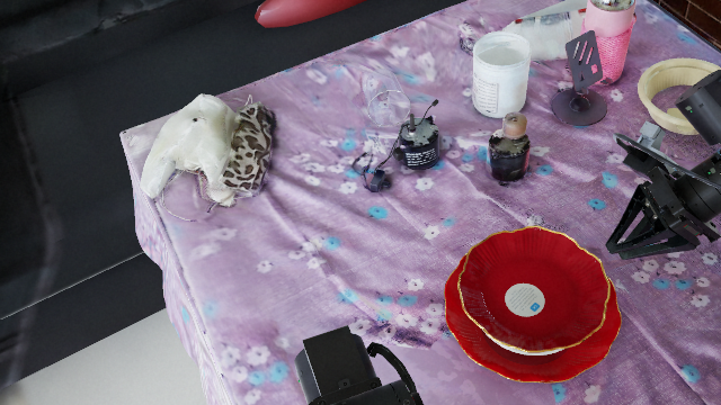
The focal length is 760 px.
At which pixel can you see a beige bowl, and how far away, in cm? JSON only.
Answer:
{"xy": [646, 86], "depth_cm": 117.0}

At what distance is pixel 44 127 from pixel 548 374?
1.35 metres

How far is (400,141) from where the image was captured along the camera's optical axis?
112.7cm

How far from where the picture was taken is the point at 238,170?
1.15 meters

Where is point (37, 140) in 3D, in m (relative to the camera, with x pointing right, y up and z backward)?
(-0.744, 0.144, -1.746)

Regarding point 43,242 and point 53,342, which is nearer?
point 43,242

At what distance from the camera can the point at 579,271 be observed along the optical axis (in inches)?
36.26

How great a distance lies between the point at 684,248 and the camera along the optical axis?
85.0 centimetres

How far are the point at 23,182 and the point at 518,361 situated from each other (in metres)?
1.21

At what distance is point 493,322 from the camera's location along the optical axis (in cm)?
88.9

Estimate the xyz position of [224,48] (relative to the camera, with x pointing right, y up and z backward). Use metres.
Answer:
(-0.342, 0.387, -1.906)

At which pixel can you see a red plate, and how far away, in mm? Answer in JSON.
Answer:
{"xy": [510, 269], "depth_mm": 938}

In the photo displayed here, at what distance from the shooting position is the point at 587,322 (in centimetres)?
87.3

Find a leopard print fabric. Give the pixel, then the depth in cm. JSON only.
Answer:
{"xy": [249, 161], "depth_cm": 115.7}

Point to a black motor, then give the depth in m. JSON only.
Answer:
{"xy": [510, 141], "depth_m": 1.093}

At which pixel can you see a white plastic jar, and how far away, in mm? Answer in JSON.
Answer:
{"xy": [501, 69], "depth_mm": 1124}

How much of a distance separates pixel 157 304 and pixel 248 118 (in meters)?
0.86

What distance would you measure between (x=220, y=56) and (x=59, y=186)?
0.51 metres

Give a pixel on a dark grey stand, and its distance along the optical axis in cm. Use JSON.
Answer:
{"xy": [587, 104], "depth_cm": 119.0}

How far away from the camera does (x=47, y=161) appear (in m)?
1.70

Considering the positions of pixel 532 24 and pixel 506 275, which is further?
pixel 532 24

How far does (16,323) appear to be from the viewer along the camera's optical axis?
67.14 inches
